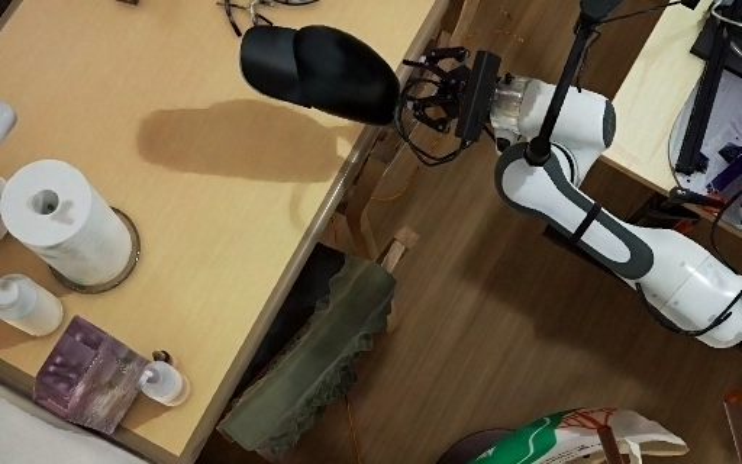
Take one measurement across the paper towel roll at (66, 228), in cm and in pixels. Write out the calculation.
True size ≈ 13.4 cm
Edges: (39, 256), (100, 195)
Apparent size = √((100 − 39)² + (256 − 195)²) = 86 px
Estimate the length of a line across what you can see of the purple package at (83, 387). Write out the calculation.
True size ≈ 13.4 cm
Edges: (64, 418), (115, 338)
Apparent size = √((115 − 64)² + (418 − 338)²) = 95 px
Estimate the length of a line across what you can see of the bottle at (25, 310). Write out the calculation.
True size ≈ 8.3 cm
Edges: (17, 327), (38, 284)
Apparent size = √((38 − 17)² + (327 − 284)²) = 48 px
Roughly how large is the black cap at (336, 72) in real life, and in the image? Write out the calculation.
True size ≈ 26.4 cm
Edges: (240, 45), (399, 90)
Apparent size = √((399 − 240)² + (90 − 45)²) = 165 px
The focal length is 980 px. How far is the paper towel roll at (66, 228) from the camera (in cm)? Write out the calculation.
Depth = focal length × true size ÷ apparent size = 980 × 13.4 ÷ 86 = 152.7 cm
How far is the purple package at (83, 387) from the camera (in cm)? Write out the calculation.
Depth = focal length × true size ÷ apparent size = 980 × 13.4 ÷ 95 = 138.2 cm
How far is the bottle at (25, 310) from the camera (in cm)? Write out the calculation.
Depth = focal length × true size ÷ apparent size = 980 × 8.3 ÷ 48 = 169.5 cm
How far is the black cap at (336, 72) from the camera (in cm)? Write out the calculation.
Depth = focal length × true size ÷ apparent size = 980 × 26.4 ÷ 165 = 156.8 cm
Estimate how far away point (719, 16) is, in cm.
177.6
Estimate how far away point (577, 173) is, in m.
1.47
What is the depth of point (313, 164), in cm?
182.9
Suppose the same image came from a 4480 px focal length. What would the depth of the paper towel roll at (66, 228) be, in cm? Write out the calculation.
Depth = focal length × true size ÷ apparent size = 4480 × 13.4 ÷ 86 = 698.0 cm
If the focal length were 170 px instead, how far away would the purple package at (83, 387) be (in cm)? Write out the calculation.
Depth = focal length × true size ÷ apparent size = 170 × 13.4 ÷ 95 = 24.0 cm
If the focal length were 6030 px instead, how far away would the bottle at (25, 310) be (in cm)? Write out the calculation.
Depth = focal length × true size ÷ apparent size = 6030 × 8.3 ÷ 48 = 1042.7 cm
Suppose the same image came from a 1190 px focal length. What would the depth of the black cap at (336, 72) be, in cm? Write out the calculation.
Depth = focal length × true size ÷ apparent size = 1190 × 26.4 ÷ 165 = 190.4 cm
